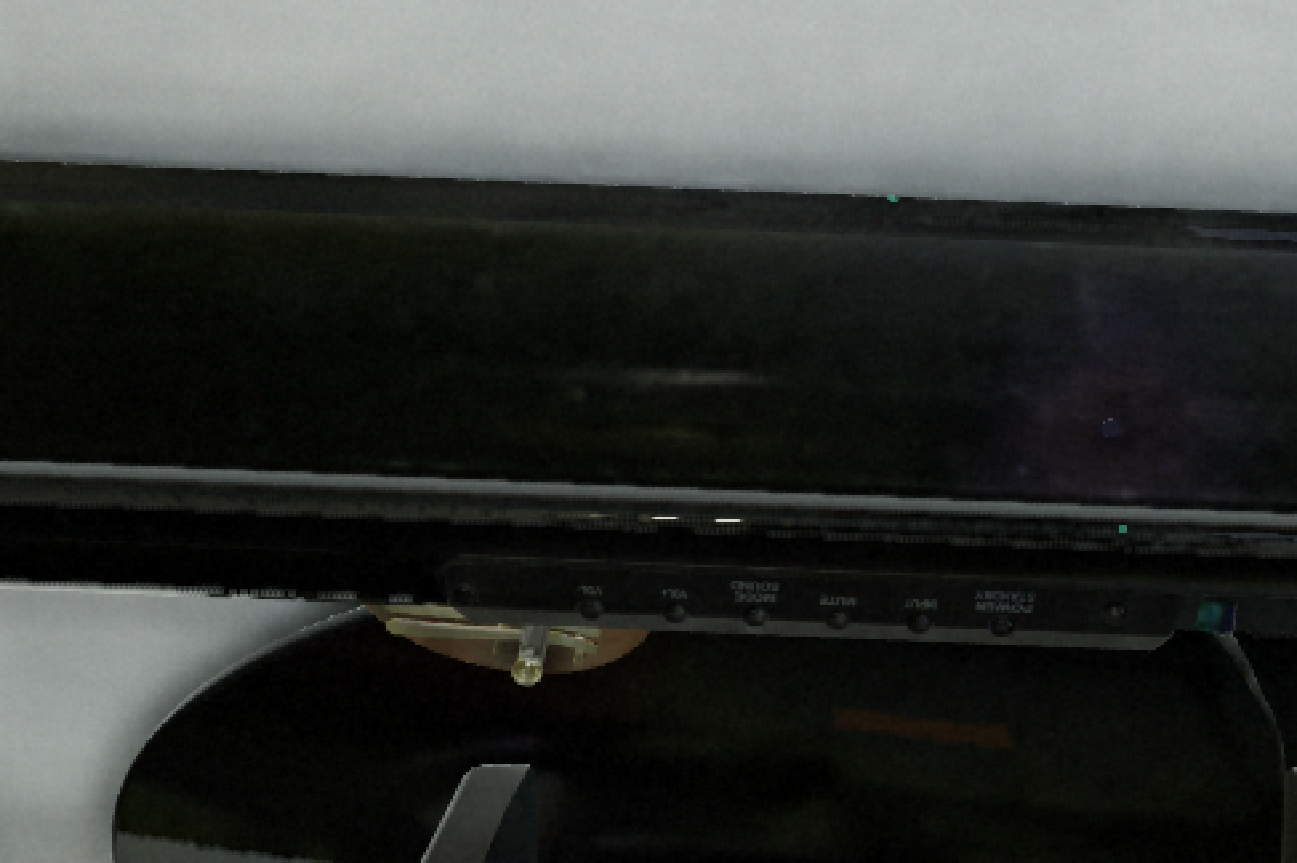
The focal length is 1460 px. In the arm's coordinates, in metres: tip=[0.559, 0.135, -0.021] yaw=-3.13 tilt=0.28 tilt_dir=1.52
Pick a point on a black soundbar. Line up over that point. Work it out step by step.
Black soundbar: at (310, 419)
Spot straight below the gripper: (900, 558)
Offset right in the picture ~ -0.093 m
Offset up in the picture ~ 0.016 m
Picture right, in the arm's axes = (cos(yaw), sin(yaw)) = (cos(-3.13), sin(-3.13)) = (-1.000, -0.012)
Picture up, in the arm's axes = (-sin(yaw), cos(yaw)) = (0.012, -1.000)
Move = offset right * picture right + offset up * picture up = -0.093 * (-1.000, -0.012) + 0.016 * (0.012, -1.000) = (0.093, -0.015) m
Goal = tip + move = (0.559, 0.135) + (0.093, -0.015) = (0.652, 0.120) m
Length of the move = sqrt(0.093**2 + (-0.015)**2) = 0.094 m
Lined up before moving (within 0.02 m)? 0.094 >= 0.02, so no
